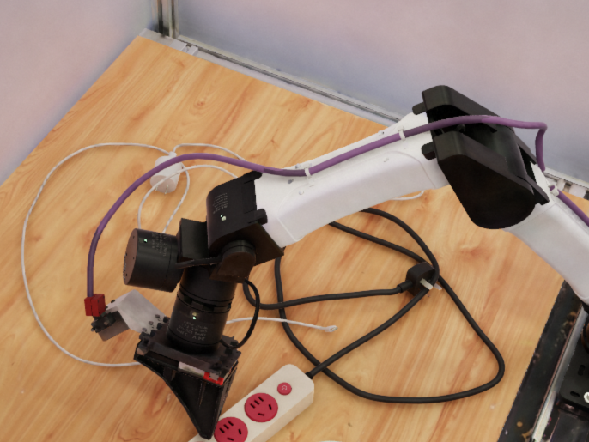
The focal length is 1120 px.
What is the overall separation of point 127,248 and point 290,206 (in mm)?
194

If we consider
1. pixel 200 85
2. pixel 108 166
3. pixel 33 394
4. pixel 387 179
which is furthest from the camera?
pixel 200 85

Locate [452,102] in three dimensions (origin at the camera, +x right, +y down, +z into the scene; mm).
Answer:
(144, -108, 1027)

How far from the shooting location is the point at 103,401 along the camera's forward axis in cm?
126.1

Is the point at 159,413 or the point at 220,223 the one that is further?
the point at 159,413

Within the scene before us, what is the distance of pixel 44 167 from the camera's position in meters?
1.489

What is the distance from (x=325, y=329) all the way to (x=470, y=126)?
353 millimetres

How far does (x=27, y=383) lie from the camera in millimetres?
1272

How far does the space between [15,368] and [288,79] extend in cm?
64.1

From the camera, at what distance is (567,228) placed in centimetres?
111.2

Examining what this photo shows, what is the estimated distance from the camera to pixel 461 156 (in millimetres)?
983

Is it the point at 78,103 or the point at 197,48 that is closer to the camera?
the point at 78,103

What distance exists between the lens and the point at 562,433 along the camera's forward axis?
49.56 inches

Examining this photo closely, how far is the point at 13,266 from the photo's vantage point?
137.9 centimetres

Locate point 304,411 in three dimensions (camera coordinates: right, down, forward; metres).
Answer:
(0.011, 0.215, 1.265)

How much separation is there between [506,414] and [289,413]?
0.818 ft

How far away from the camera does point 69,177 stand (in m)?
1.480
